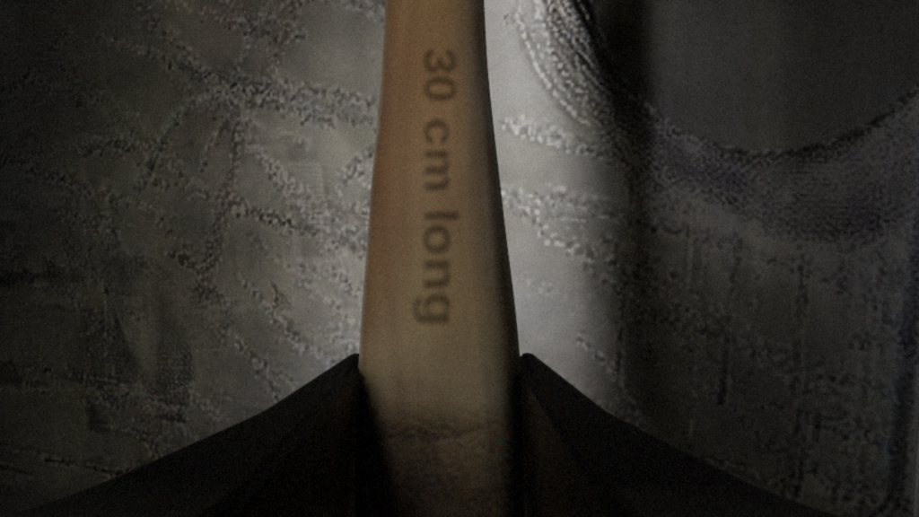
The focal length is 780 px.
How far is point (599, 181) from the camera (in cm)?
18.2
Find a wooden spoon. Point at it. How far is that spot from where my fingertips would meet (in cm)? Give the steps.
Where the fingertips would meet: pixel (434, 374), depth ≈ 12.4 cm
Wooden spoon: pixel (455, 319), depth ≈ 10.5 cm
Forward = object depth − fingertip depth = 10.5 − 12.4 = -1.9 cm
Right of the fingertips ≈ 0.3 cm
Down from the fingertips ≈ -1.0 cm
Distance = √(forward² + right² + down²) = √((-1.9)² + 0.3² + (-1.0)²) = 2.2 cm
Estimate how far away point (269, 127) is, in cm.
21.4
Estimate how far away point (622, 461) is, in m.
0.066
